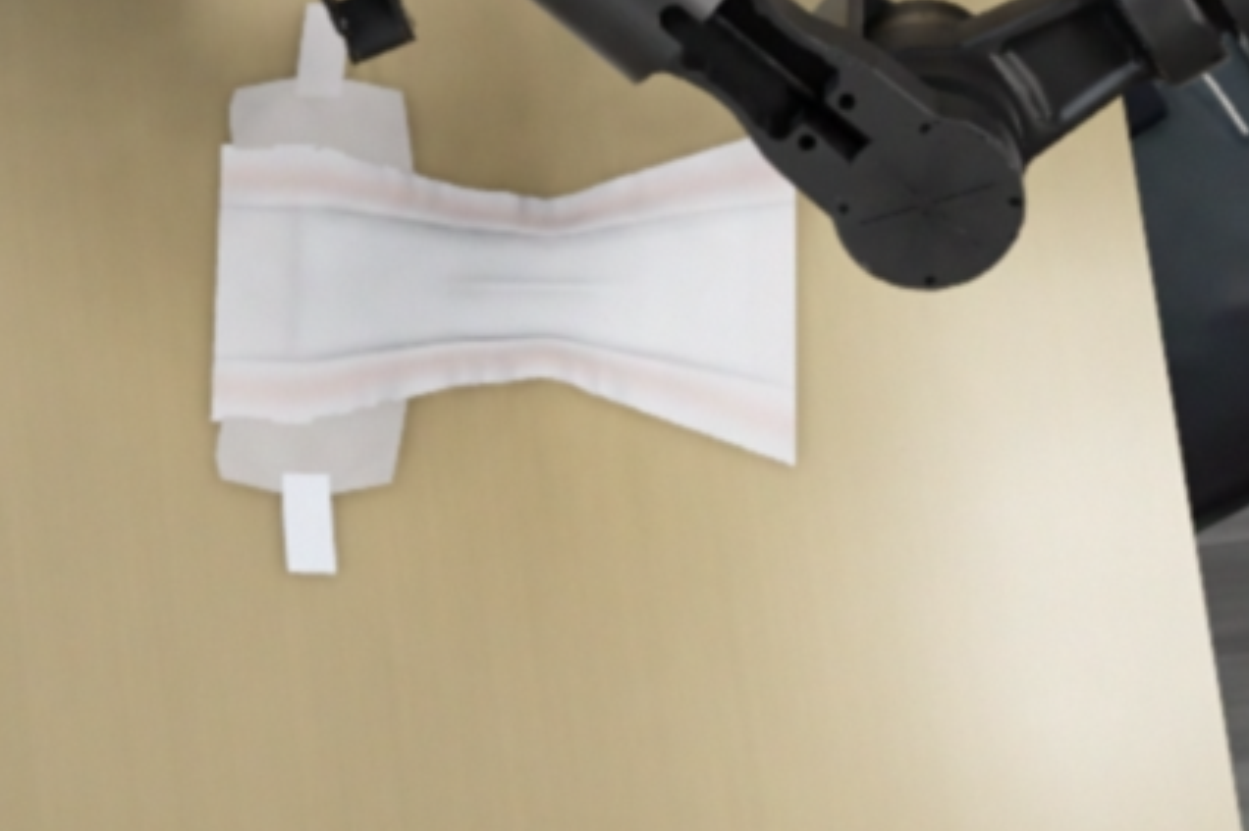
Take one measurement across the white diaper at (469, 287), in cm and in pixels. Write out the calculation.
Actual size ≈ 31.9 cm
Opposite edges: (217, 287), (794, 287)
Size in the image = 794 - 217 = 577 px
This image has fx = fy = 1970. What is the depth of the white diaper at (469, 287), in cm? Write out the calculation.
Depth = focal length · actual size / size in the image = 1970 · 31.9 / 577 = 108.9 cm
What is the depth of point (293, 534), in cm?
108.4
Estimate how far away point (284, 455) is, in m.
1.091
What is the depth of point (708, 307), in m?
1.084
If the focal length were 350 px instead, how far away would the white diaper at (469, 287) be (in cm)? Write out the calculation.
Depth = focal length · actual size / size in the image = 350 · 31.9 / 577 = 19.4 cm
